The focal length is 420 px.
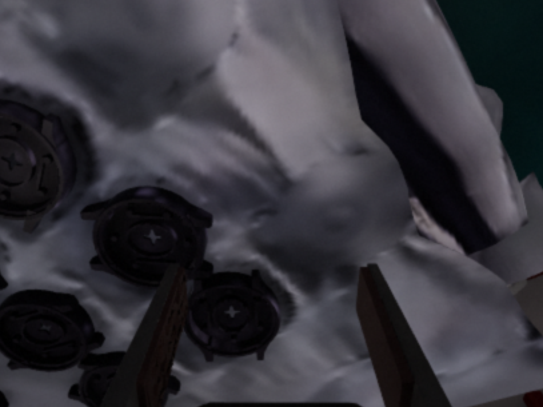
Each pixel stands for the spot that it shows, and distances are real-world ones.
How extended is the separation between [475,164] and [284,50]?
9.9 cm

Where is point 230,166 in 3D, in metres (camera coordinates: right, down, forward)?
(-0.017, -0.015, 0.171)

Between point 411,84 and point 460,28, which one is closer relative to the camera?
point 411,84

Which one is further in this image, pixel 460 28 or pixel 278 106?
pixel 460 28

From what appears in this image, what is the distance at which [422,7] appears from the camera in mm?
159

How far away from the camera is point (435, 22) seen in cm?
16.2

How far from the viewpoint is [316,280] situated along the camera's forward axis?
0.199 meters

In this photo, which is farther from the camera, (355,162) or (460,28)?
(460,28)

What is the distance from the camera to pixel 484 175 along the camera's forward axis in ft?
0.615

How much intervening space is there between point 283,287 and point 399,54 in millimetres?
114

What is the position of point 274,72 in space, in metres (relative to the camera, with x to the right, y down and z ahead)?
(0.001, -0.049, 0.155)

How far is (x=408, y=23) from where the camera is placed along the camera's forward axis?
160mm

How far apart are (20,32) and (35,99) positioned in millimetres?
24

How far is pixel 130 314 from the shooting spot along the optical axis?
21.0 cm

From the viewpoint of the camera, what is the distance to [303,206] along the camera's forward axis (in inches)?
7.07

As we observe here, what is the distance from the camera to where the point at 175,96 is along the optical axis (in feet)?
0.523

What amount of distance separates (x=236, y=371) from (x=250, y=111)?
0.486 feet
